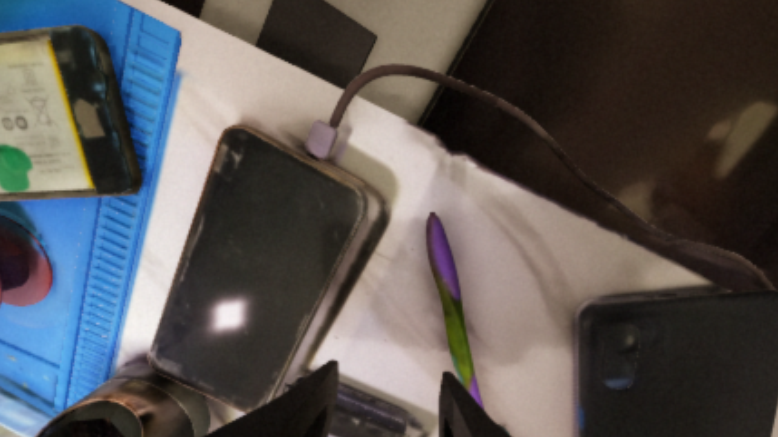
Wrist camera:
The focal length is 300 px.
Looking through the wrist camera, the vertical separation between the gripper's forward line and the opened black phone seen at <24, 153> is 7.6 cm up.
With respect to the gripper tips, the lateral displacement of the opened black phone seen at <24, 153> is 18.6 cm to the left.
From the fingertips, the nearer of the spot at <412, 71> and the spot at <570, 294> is the spot at <570, 294>.
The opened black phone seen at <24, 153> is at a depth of 15.1 cm.
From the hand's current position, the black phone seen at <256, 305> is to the left.
